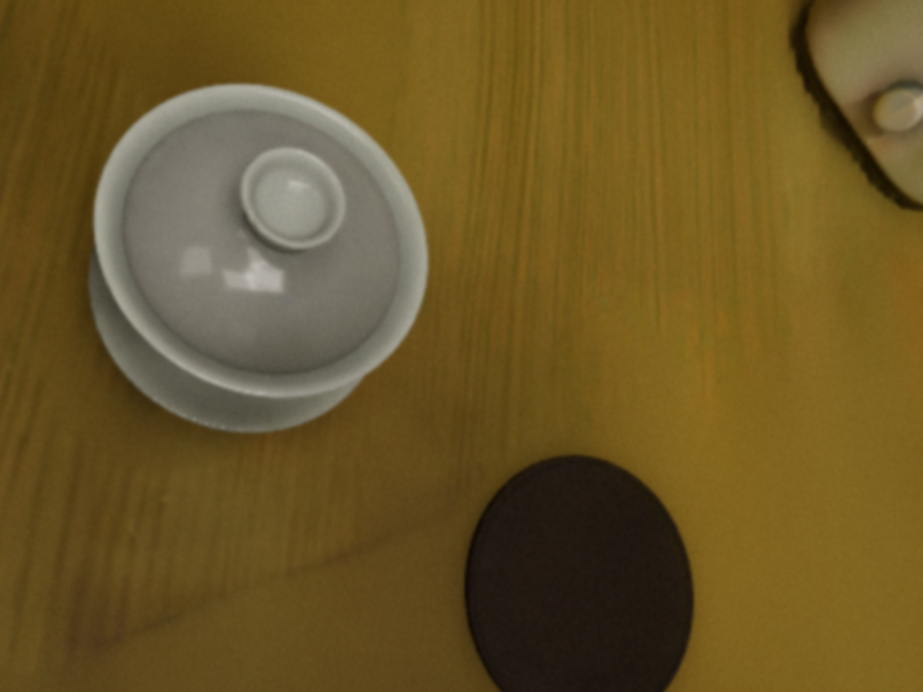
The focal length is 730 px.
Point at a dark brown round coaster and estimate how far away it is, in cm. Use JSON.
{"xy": [604, 602], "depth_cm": 27.3}
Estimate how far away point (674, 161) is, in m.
0.340
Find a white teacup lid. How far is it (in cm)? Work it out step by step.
Location: (278, 222)
Edge pixels: (123, 241), (400, 241)
Apparent size = 400 - 123 = 277 px
Real size ~ 7.3 cm
Depth = focal length * real size / apparent size = 730 * 7.3 / 277 = 19.2 cm
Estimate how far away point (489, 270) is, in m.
0.288
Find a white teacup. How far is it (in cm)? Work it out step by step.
Location: (125, 288)
Edge pixels: (139, 118), (381, 361)
Apparent size = sqrt((381 - 139)**2 + (361 - 118)**2) = 343 px
Real size ~ 8.7 cm
Depth = focal length * real size / apparent size = 730 * 8.7 / 343 = 18.5 cm
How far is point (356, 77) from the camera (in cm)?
28.3
